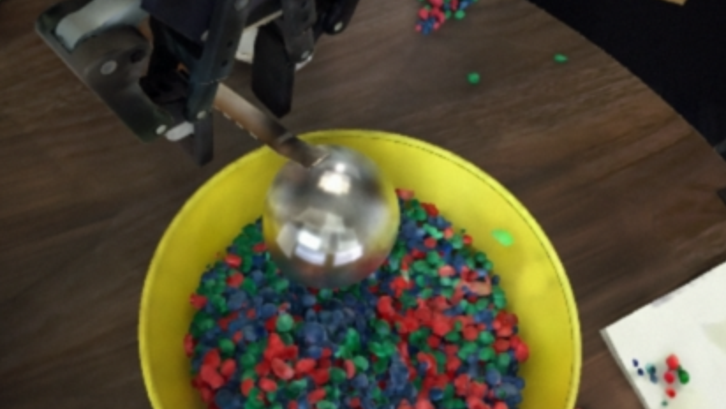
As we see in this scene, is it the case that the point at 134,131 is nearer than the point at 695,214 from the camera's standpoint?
Yes

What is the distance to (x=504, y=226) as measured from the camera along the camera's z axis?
33.8cm

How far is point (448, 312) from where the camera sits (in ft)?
1.10

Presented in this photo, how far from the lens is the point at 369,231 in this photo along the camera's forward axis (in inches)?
12.03

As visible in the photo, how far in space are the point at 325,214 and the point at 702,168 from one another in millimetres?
274

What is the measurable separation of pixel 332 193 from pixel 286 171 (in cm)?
2.4

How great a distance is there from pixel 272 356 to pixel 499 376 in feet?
0.31

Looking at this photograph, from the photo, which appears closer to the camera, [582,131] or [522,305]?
[522,305]

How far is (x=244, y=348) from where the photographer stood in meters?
0.30

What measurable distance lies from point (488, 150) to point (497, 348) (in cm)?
14.2

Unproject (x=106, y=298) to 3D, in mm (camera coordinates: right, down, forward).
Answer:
(-118, 43, 351)

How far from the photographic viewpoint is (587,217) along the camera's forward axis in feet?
1.37

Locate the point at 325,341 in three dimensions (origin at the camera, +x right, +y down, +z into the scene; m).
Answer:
(-0.016, 0.058, 0.316)

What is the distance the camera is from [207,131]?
1.006 feet

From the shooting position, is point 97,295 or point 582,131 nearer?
point 97,295

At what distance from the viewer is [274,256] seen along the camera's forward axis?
0.31 meters

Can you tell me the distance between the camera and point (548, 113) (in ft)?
1.48
